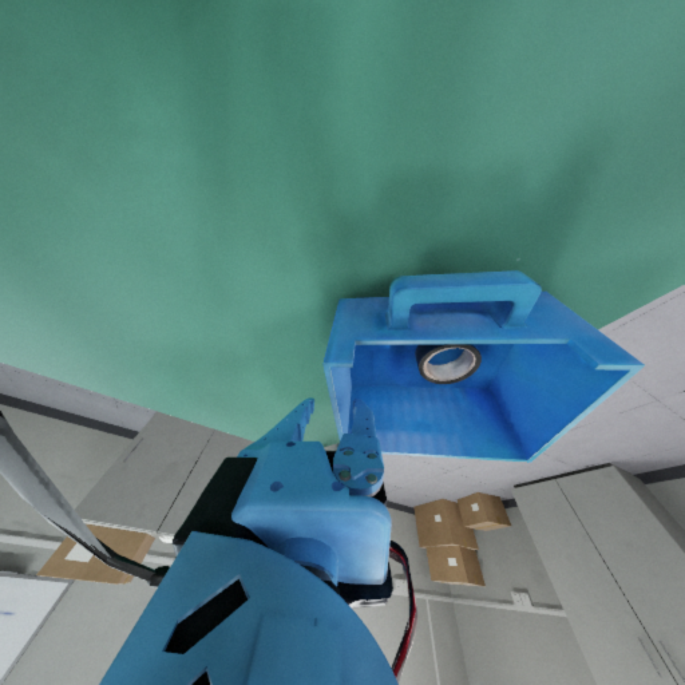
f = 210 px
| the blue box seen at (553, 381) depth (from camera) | 152 millimeters |
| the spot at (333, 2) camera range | 90 millimeters |
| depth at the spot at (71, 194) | 147 millimeters |
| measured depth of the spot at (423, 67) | 99 millimeters |
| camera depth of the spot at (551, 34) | 91 millimeters |
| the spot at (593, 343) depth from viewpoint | 117 millimeters |
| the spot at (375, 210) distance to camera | 138 millimeters |
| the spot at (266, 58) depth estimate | 101 millimeters |
